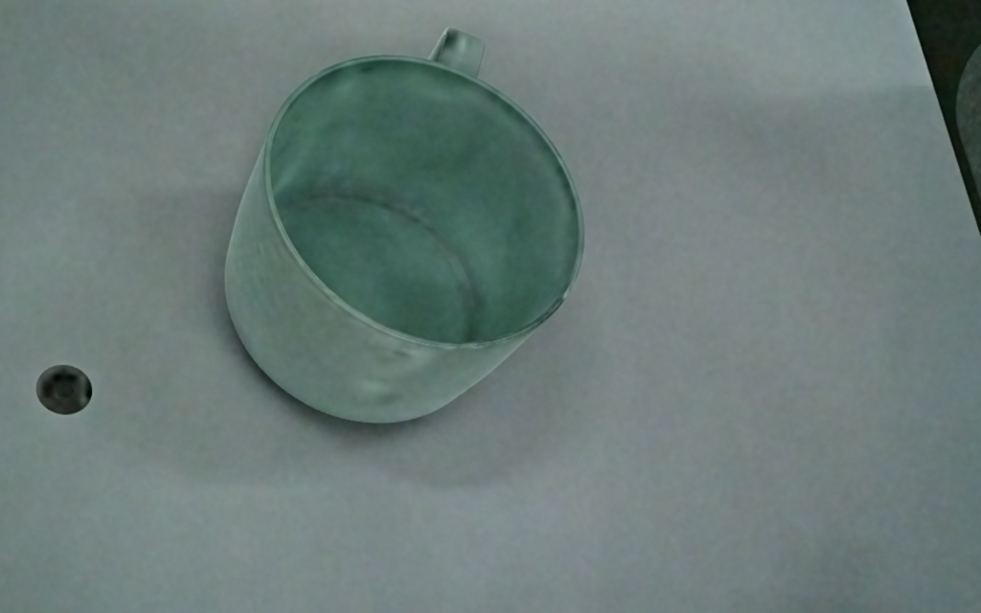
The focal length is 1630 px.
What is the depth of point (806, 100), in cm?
81.7
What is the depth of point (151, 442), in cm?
59.4
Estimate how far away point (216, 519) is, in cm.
59.0
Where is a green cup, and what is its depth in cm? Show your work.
Pixel: (389, 168)
Edge pixels: (238, 335), (542, 129)
Size in the image = √((542 - 238)² + (335 - 129)²) = 367 px
Real size ≈ 14.1 cm
Distance from the camera = focal length · real size / size in the image = 1630 · 14.1 / 367 = 62.6 cm
